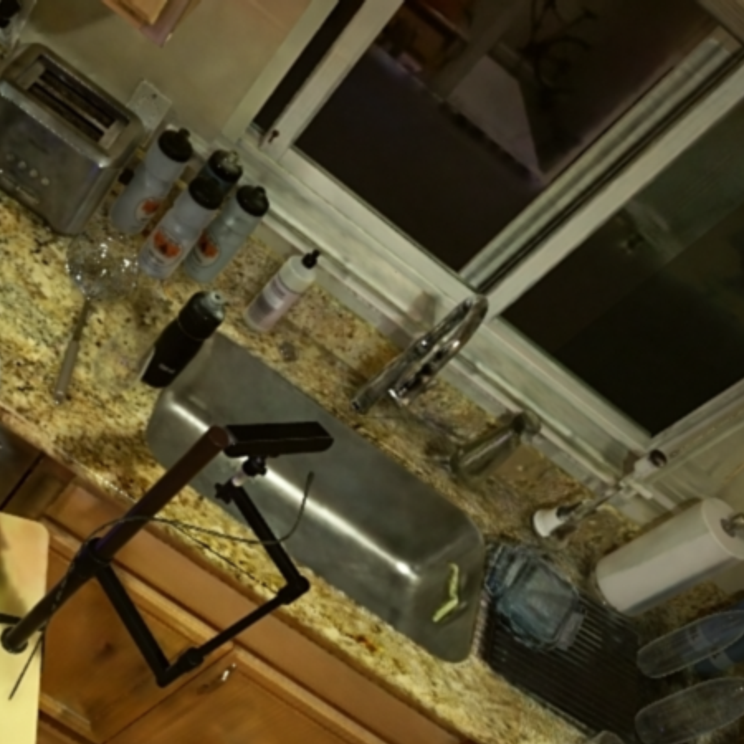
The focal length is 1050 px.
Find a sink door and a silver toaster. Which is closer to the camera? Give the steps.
Sink door: at (225, 711), depth ≈ 209.2 cm
Silver toaster: at (22, 138), depth ≈ 178.5 cm
Compare the depths: 178.5 < 209.2
Closer to the camera: silver toaster
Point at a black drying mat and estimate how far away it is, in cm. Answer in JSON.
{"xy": [567, 678], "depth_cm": 201.0}
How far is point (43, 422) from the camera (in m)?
1.676
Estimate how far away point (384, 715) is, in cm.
192.2
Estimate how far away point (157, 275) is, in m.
1.976
